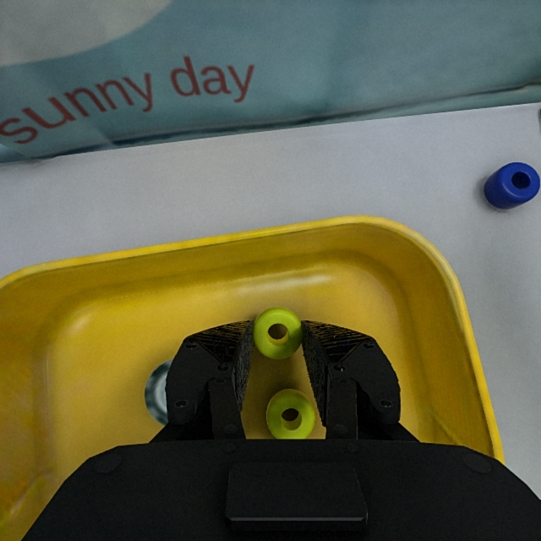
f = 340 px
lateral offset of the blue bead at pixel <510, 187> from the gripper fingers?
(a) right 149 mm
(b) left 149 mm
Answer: a
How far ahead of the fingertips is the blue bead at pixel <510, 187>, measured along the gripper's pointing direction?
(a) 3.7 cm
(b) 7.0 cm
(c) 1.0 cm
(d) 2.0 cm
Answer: a
